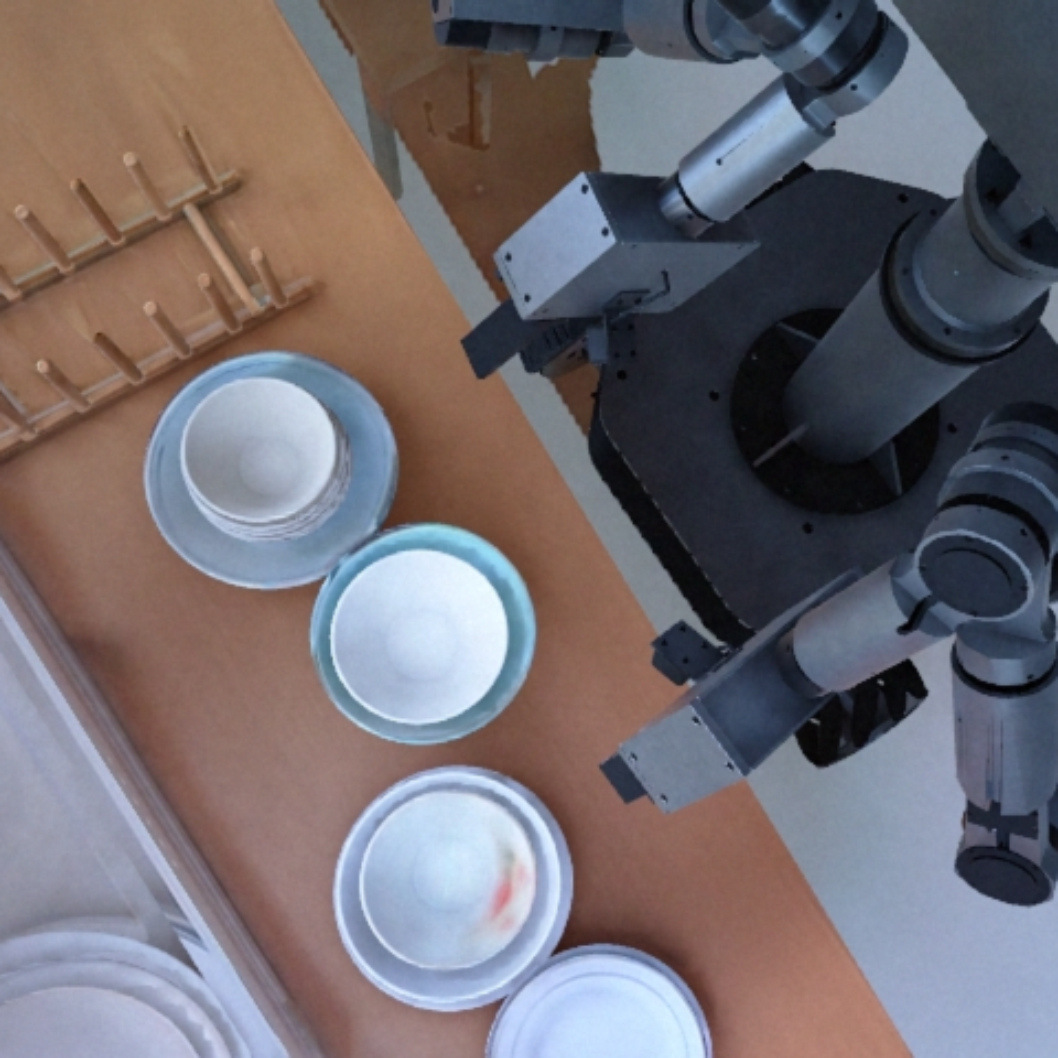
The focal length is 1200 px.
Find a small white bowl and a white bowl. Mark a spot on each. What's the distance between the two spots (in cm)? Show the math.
Small white bowl: pixel (430, 895), depth ≈ 82.3 cm
White bowl: pixel (426, 649), depth ≈ 85.8 cm
Offset across the image ≈ 16.6 cm
Depth offset = 85.8 − 82.3 = 3.5 cm
Distance = √(offset across the image² + depth offset²) = √(16.6² + 3.5²) = 17.0 cm
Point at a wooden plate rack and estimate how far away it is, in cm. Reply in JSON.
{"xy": [184, 353], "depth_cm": 85.8}
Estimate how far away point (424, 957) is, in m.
0.78
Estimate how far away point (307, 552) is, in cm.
84.8
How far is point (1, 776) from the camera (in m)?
0.80
